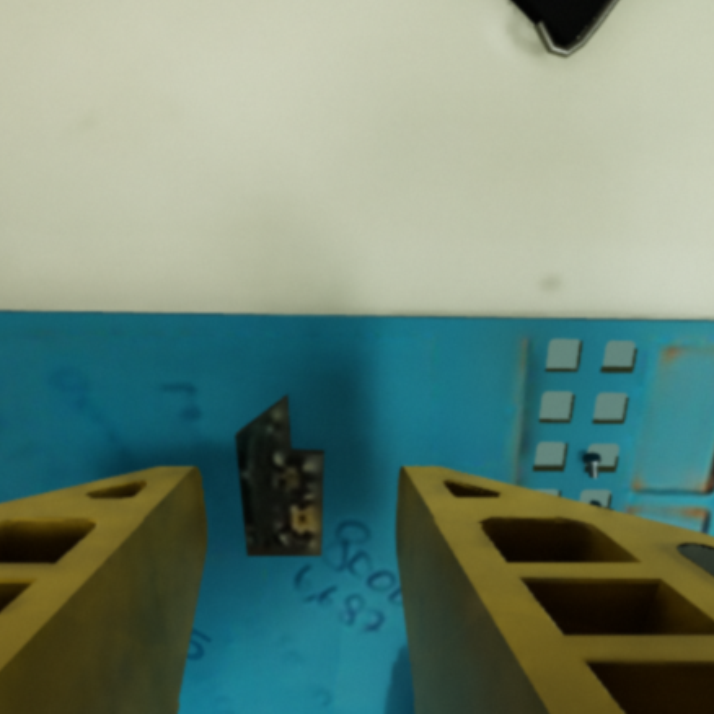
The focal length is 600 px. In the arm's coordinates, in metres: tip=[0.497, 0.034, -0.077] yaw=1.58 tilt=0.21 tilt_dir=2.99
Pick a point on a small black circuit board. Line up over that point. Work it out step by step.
Small black circuit board: at (297, 491)
Going straight down, the gripper lands at: (301, 463)
Offset right in the picture ~ 0.000 m
Offset up in the picture ~ -0.005 m
Picture right, in the arm's axes = (cos(yaw), sin(yaw)) = (cos(1.58), sin(1.58)) = (-0.009, 1.000)
Picture up, in the arm's axes = (-sin(yaw), cos(yaw)) = (-1.000, -0.009)
Move = offset right * picture right + offset up * picture up = 0.000 * (-0.009, 1.000) + (-0.005) * (-1.000, -0.009) = (0.005, 0.000) m
Goal = tip + move = (0.497, 0.034) + (0.005, 0.000) = (0.502, 0.034) m
Distance to move = sqrt(0.005**2 + 0.000**2) = 0.005 m
Lined up already (within 0.02 m)? 0.005 < 0.02, so yes
